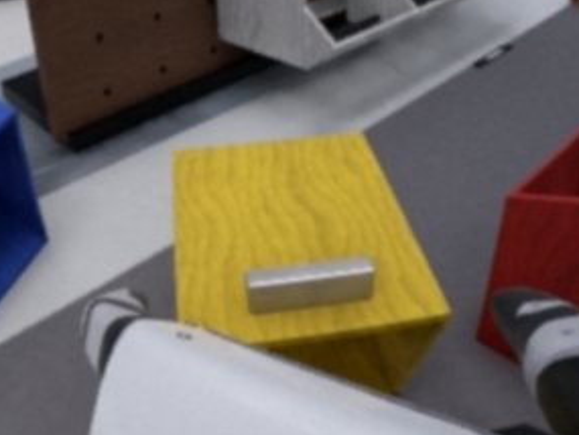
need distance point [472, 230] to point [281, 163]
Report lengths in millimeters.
about 121 mm
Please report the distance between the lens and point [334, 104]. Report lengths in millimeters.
about 415 mm
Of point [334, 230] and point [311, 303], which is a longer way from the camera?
point [334, 230]
